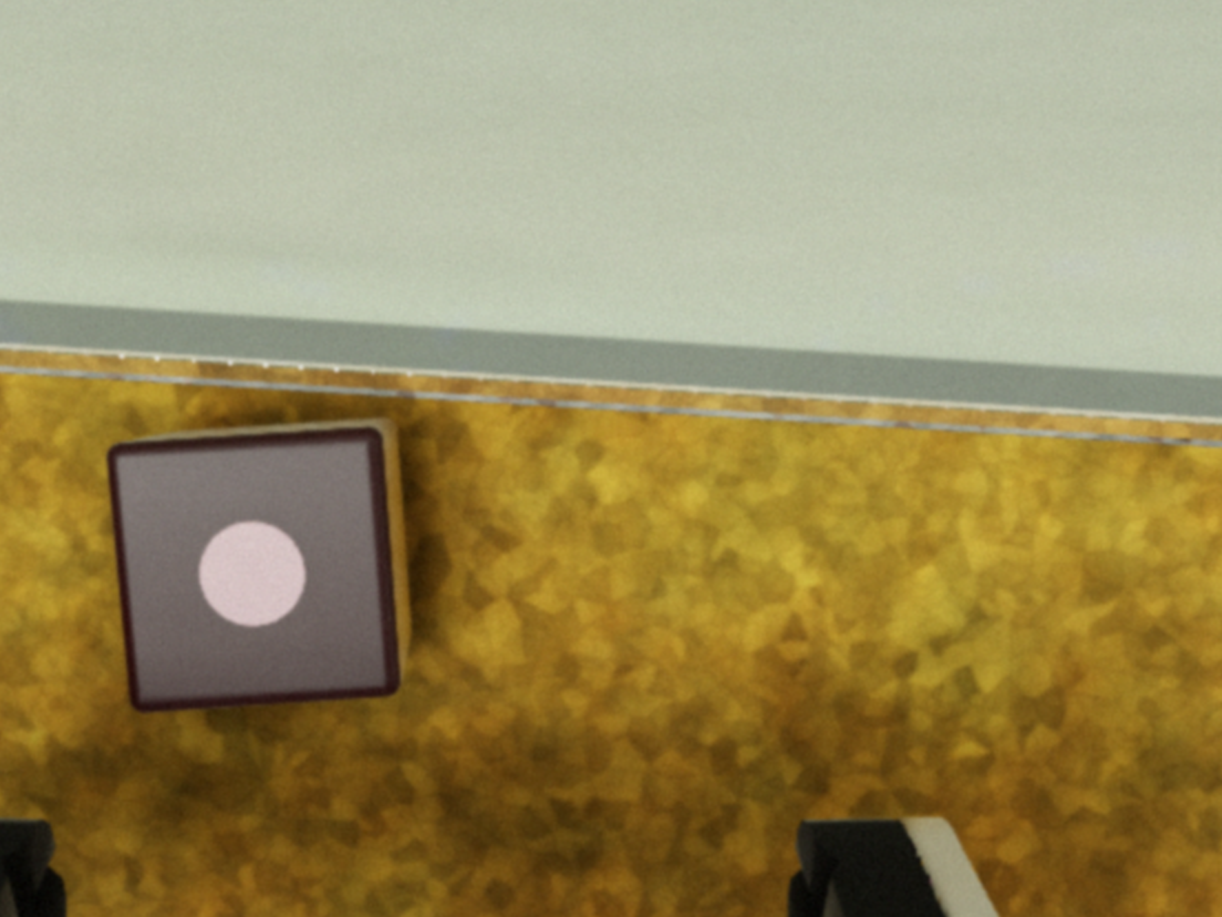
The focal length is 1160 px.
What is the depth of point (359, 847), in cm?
19.1
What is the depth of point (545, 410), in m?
0.185
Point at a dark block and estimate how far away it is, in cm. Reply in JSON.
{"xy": [244, 577], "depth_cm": 15.0}
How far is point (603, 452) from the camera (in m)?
0.186
